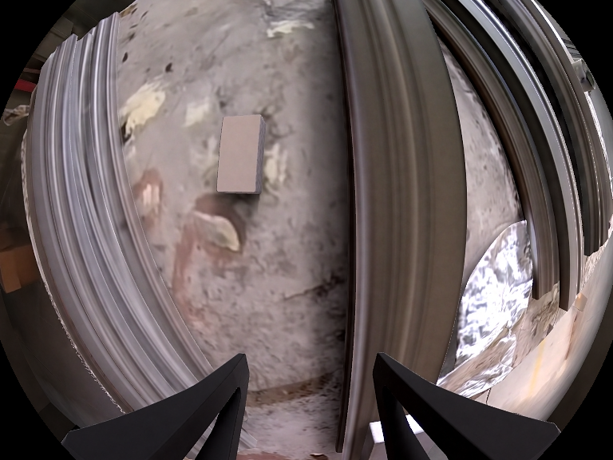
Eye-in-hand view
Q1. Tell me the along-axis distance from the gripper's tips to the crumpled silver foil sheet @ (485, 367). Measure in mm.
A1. 75 mm

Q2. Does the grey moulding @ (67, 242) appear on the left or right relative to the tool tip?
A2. Left

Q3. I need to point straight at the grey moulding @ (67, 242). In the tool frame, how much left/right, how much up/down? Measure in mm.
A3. Left by 222 mm, then up by 37 mm

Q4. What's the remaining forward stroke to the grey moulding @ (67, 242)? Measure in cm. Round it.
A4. 5 cm

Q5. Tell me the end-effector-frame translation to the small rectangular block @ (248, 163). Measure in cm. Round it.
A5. Left by 4 cm, then up by 9 cm, then forward by 9 cm

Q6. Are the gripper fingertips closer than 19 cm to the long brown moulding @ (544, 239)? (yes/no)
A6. No

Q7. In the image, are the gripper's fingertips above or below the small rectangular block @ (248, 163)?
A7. Below

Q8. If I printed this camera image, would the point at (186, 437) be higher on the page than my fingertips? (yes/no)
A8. No

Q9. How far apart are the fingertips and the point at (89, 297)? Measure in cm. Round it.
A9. 20 cm

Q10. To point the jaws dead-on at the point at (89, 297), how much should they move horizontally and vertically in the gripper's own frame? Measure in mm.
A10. Left by 197 mm, then down by 12 mm

